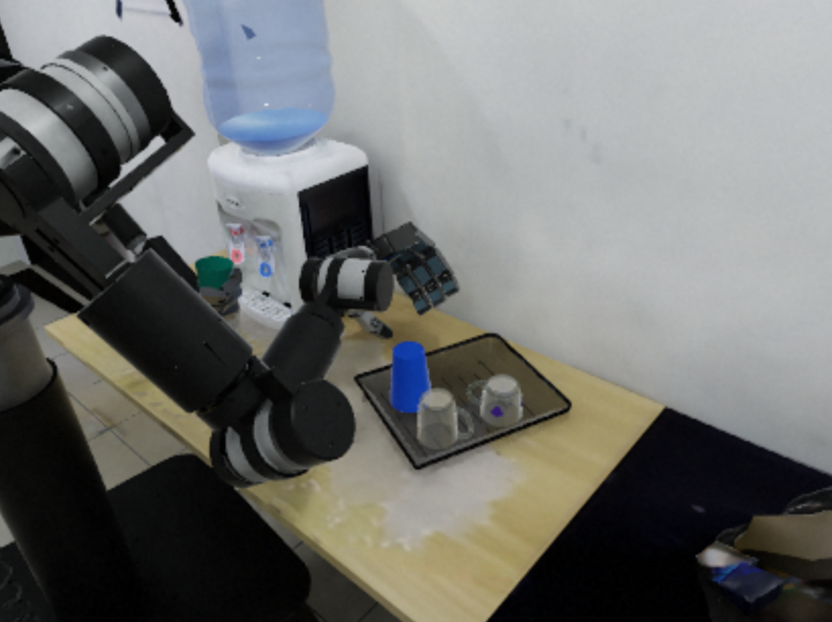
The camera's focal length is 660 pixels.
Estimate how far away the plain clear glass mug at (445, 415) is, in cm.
110.7
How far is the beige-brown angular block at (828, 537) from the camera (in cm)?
79.4
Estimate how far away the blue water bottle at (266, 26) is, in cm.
117.5
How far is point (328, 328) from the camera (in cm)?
75.4
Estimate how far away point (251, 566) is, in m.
1.34
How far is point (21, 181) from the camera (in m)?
0.49
